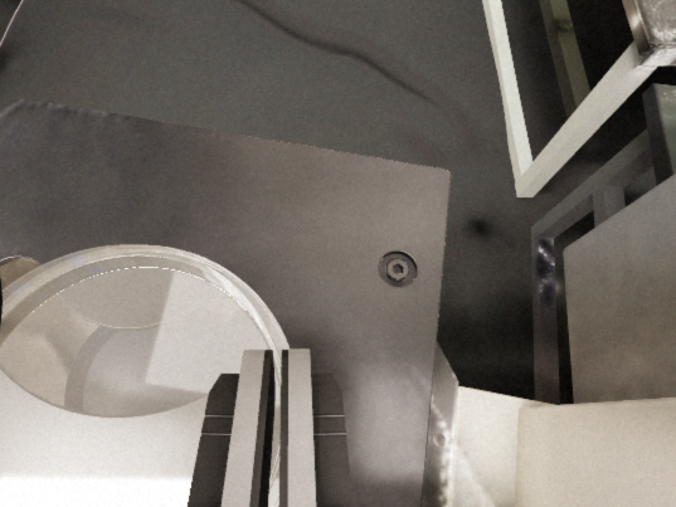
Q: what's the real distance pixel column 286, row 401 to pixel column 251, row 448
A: 1.2 cm
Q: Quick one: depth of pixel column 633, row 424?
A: 9.4 cm
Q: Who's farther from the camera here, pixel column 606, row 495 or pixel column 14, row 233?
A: pixel column 14, row 233
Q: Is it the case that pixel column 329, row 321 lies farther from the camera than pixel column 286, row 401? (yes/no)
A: yes
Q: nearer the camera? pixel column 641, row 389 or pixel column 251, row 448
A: pixel column 251, row 448
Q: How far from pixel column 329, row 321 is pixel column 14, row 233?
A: 10.8 cm
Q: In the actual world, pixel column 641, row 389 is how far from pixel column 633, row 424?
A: 4.3 cm
